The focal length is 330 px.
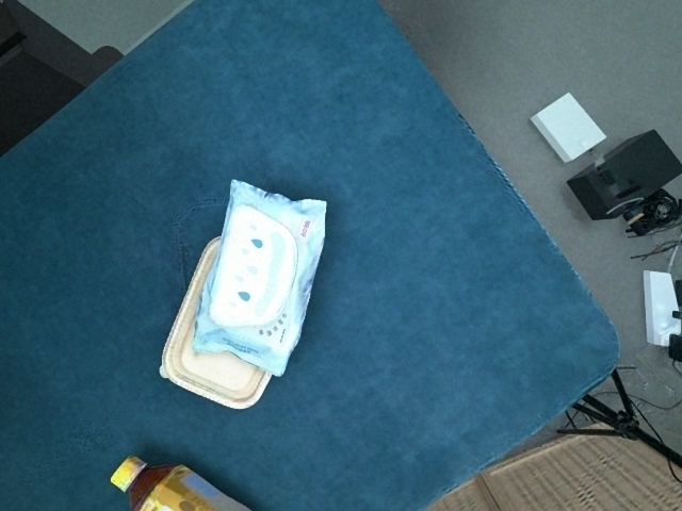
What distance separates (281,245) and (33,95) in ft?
1.594

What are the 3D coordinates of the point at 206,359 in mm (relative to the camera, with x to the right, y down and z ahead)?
(-156, 121, 378)

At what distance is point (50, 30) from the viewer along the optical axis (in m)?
0.538

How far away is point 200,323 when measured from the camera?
1.148 feet

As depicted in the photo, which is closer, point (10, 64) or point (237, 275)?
point (237, 275)

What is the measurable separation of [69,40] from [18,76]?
7.51 inches

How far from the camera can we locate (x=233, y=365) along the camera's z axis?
37.7cm

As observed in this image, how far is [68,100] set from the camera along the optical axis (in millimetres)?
531

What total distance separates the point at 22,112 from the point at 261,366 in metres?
0.549

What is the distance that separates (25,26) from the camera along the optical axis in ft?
1.541

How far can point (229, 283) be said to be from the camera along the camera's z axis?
34.1cm

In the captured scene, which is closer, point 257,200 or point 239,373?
point 257,200

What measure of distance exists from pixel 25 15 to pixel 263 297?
584 mm

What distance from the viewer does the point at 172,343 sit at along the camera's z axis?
378mm

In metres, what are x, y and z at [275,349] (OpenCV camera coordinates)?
(-0.070, 0.101, 0.347)

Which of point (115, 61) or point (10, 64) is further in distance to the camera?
point (115, 61)

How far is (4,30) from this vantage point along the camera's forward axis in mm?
414

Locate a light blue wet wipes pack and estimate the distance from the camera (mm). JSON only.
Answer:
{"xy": [255, 237], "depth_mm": 338}

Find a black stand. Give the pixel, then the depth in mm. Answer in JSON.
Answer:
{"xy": [623, 422], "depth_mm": 746}
